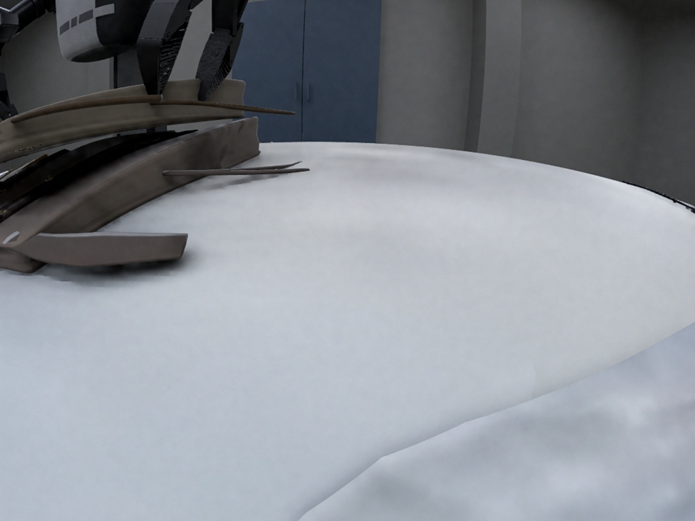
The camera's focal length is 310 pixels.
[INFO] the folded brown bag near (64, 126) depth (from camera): 118 millimetres.
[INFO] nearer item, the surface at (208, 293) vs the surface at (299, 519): The surface at (299, 519).
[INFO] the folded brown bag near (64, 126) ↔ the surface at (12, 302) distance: 111 millimetres.
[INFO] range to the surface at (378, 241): 144 millimetres.
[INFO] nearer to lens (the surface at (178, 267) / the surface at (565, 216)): The surface at (178, 267).
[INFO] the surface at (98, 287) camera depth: 97 millimetres.
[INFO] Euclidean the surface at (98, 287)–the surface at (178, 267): 38 millimetres.
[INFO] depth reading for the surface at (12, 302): 79 millimetres.
